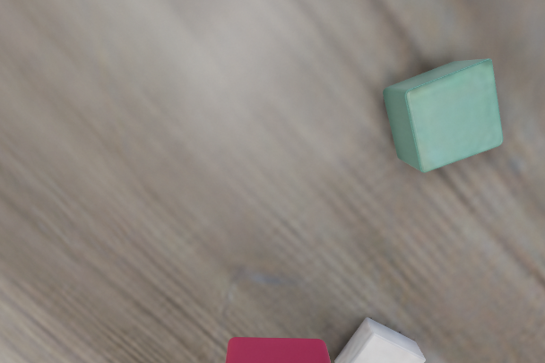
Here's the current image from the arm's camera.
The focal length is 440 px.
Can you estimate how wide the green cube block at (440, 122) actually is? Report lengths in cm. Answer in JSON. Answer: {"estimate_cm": 3.9}
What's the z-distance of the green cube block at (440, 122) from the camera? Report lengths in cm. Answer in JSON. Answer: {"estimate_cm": 15.2}
